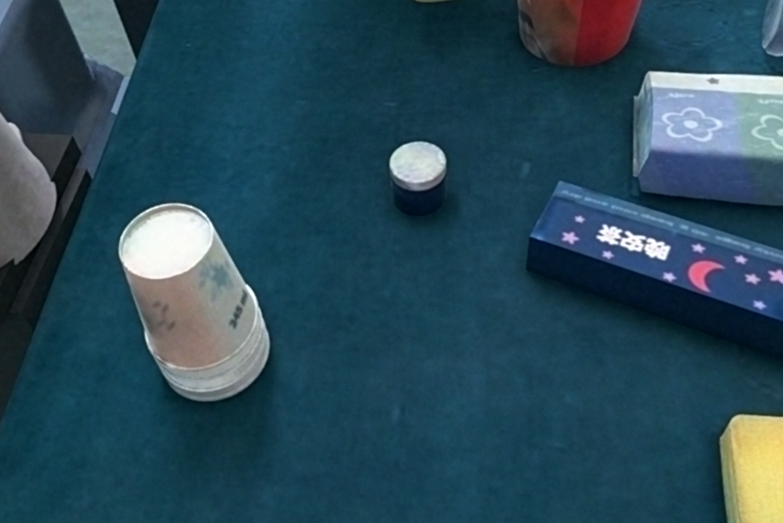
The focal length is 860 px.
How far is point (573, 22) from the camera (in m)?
0.64
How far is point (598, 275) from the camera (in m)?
0.54
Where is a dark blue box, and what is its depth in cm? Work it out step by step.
Pixel: (680, 263)
Opposite edges: (661, 317), (693, 222)
Size in pixels = √((693 - 661)² + (317 - 222)²) = 100 px
Actual size ≈ 6.1 cm
Depth = focal length × actual size / size in pixels = 860 × 6.1 / 100 = 52.5 cm
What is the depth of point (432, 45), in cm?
71.5
